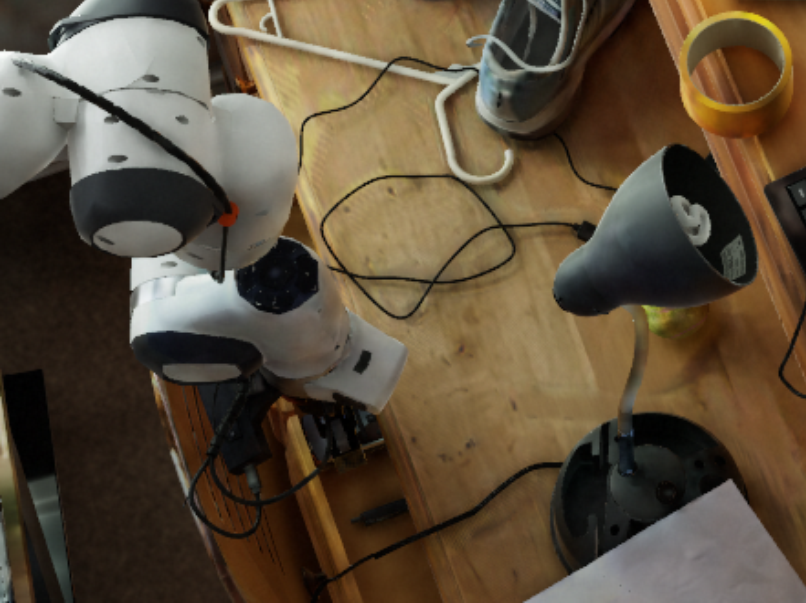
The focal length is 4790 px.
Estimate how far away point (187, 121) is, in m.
3.669
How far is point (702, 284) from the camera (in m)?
3.717
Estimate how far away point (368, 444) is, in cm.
429.2
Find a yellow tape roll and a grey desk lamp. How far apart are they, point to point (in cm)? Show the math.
Yellow tape roll: pixel (713, 28), depth ~ 385.4 cm
Grey desk lamp: pixel (680, 198), depth ~ 375.5 cm
Gap in the image plane ~ 13.3 cm
Depth gap = 385.4 - 375.5 = 9.9 cm
Distance = sqrt(gap in the image plane**2 + depth gap**2) = sqrt(13.3**2 + 9.9**2) = 16.6 cm
